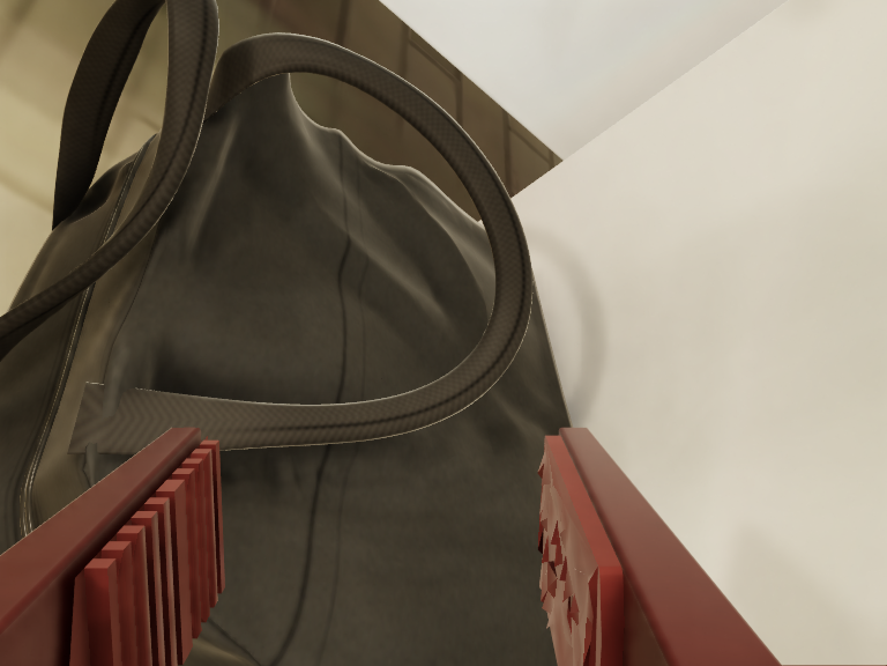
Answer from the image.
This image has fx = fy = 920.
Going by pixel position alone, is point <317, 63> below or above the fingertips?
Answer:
Above
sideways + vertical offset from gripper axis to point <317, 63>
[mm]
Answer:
30 to the left, then 78 up
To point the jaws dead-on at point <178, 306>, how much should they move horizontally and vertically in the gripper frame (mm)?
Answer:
65 to the left, then 9 up
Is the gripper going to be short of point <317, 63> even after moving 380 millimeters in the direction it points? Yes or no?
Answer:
No
